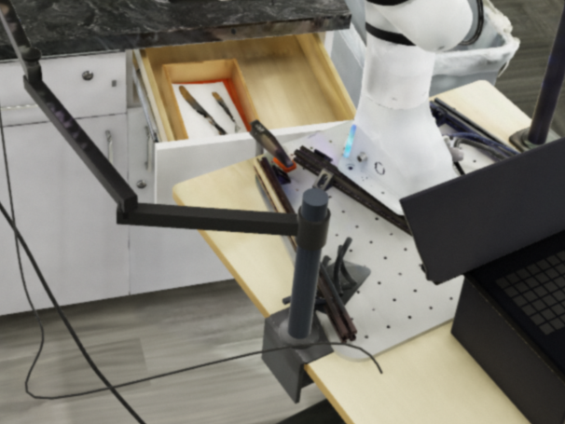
Q1. what depth is the laptop located at (510,229) at
[feet]
A1. 5.2

Q2. Find the distance between point (347,282) and the laptop located at (510,229). [feet]
A2. 1.0

Q3. Which is nearer to us in this shot, point (151,147) or point (553,313)?
A3. point (553,313)

Q4. distance from point (378,138) to point (0,61)? [feet]
A4. 2.6

Q5. Work out how far point (0,61) is from the camera's viewpoint. [feet]
A5. 7.3

Q6. How far back from the lens is point (245,91)? [feet]
A6. 7.5

